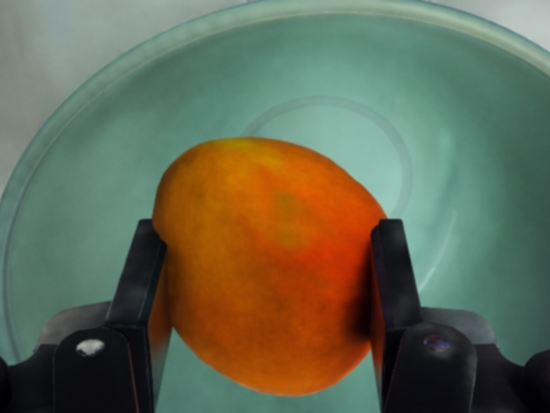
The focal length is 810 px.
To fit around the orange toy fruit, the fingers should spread 0.04 m.
